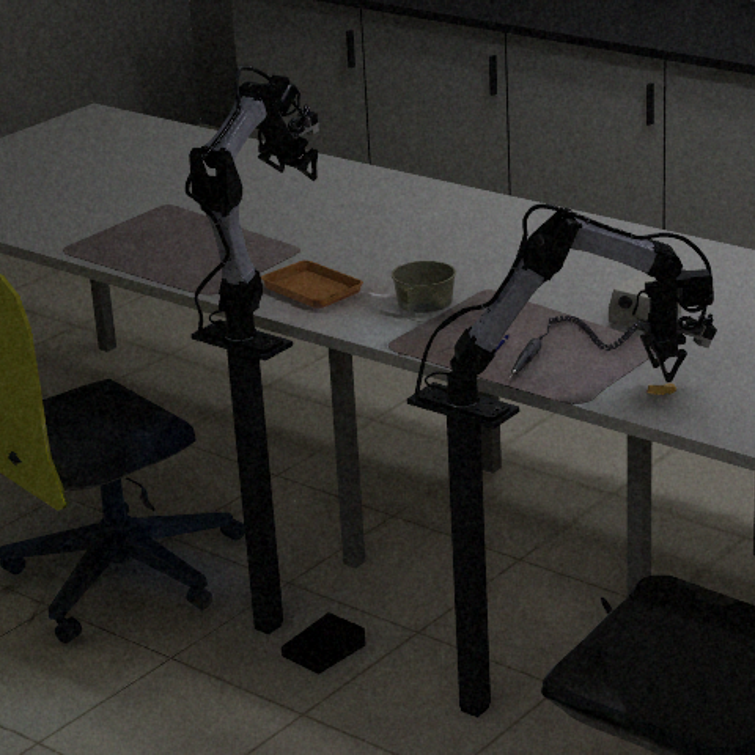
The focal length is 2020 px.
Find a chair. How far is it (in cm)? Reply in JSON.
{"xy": [19, 441], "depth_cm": 475.3}
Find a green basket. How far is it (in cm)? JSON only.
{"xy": [428, 290], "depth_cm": 464.0}
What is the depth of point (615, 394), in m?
4.259
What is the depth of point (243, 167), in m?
5.613
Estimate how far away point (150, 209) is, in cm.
533.5
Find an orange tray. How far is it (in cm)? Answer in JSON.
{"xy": [326, 285], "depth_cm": 482.8}
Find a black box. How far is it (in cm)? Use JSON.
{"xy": [331, 648], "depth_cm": 473.0}
